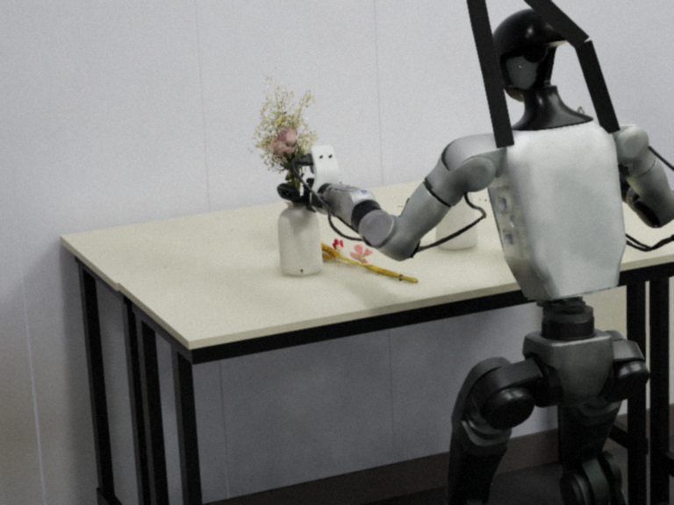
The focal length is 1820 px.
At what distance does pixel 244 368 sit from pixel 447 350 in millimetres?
498

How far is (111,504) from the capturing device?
3.801m

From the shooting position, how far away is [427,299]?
320.3 centimetres

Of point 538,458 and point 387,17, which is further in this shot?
point 538,458

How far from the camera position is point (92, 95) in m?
3.713

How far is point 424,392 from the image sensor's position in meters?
4.190

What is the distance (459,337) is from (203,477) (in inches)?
26.60

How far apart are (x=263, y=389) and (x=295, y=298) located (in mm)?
820

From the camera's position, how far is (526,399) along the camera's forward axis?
3.023 m

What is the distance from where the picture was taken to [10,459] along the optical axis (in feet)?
12.551

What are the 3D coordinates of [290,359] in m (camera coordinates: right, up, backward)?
(-0.102, -0.238, -4.034)

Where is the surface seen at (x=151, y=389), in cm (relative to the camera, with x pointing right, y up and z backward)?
(-34.8, -25.7, -340.8)

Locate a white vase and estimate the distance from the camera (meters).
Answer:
(290,223), 3.340 meters

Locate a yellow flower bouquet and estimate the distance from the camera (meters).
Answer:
[365, 265], 3.383 meters

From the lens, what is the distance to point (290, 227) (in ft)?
10.959

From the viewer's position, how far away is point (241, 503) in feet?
13.304

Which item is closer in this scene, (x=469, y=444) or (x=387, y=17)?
(x=469, y=444)

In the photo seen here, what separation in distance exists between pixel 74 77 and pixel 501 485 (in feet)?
4.594

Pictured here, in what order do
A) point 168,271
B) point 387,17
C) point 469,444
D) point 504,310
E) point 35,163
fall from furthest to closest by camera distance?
point 504,310 → point 387,17 → point 35,163 → point 168,271 → point 469,444
